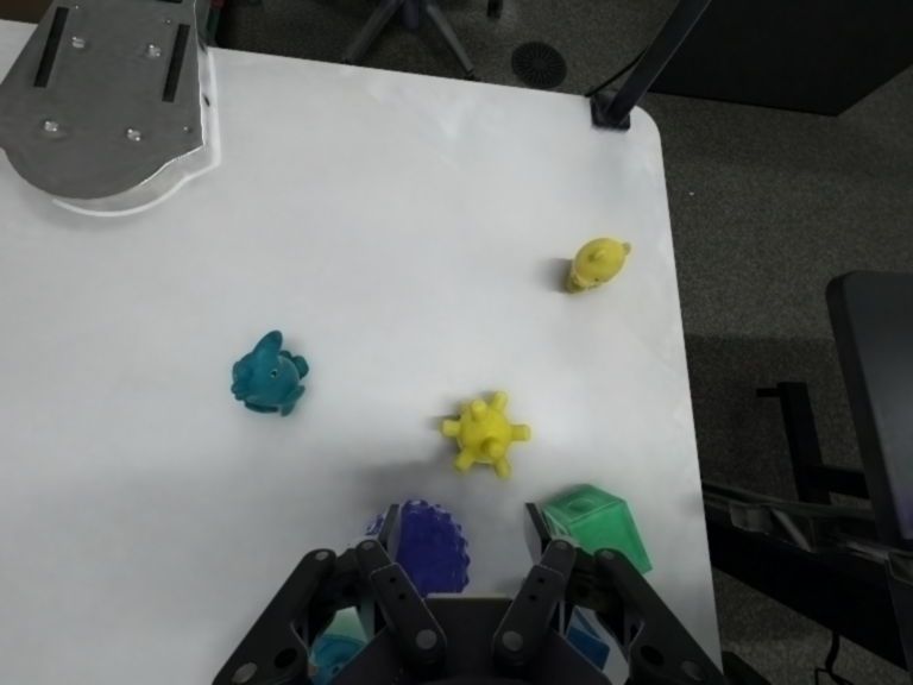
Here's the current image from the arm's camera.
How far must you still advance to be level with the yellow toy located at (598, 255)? 74 mm
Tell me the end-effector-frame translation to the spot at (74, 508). 314 mm to the left, then 32 mm down, then 65 mm forward
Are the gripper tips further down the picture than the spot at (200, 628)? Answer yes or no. no
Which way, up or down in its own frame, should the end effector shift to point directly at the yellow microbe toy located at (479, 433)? up
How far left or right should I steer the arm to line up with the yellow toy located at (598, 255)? 114 mm to the right
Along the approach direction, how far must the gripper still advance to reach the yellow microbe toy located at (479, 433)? 63 mm
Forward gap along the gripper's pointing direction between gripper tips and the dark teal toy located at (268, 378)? 48 mm
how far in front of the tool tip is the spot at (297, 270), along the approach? 125 mm
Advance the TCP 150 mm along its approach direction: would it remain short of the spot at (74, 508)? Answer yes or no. no
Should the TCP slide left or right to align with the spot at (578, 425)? right
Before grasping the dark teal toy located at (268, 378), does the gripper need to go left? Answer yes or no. yes
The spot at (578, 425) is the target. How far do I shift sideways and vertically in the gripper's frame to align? 118 mm to the right, then 19 mm up
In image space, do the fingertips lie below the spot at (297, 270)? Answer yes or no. yes
